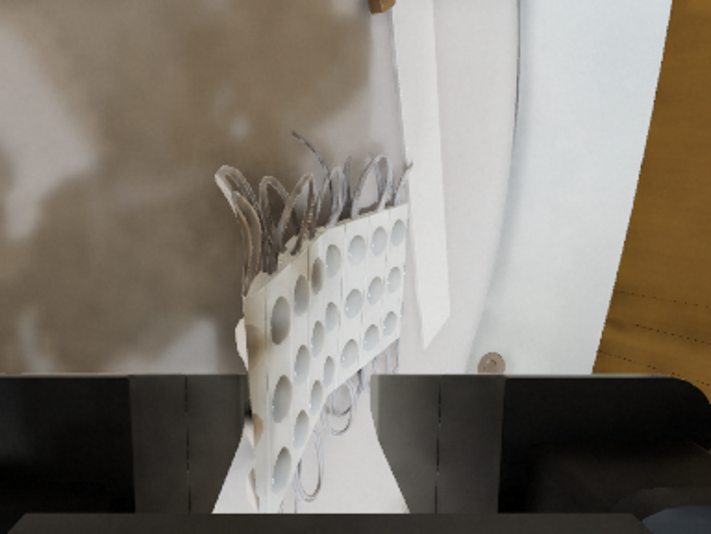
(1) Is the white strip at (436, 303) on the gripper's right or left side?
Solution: Right.
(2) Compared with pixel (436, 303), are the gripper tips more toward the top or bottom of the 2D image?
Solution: Bottom.
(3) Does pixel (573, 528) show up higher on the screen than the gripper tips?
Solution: No.
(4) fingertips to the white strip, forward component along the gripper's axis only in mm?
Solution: 161 millimeters.
